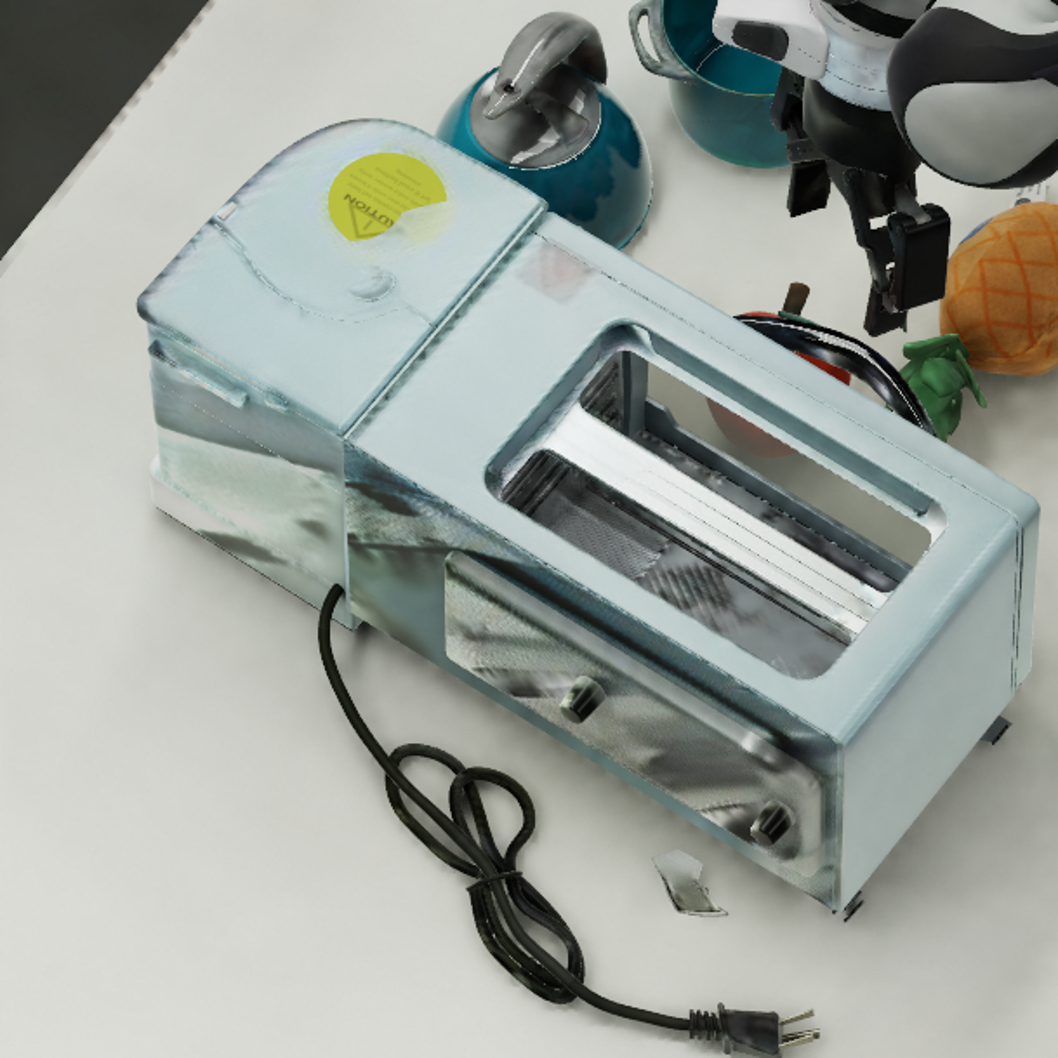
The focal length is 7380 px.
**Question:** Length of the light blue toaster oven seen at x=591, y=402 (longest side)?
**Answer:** 0.50 m.

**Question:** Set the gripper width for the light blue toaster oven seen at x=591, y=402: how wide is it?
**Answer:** 0.24 m.

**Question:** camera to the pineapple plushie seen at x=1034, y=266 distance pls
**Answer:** 4.02 m.

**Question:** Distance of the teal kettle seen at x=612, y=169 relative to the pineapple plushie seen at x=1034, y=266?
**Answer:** 0.24 m.

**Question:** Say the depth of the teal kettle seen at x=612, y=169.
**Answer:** 4.07 m.

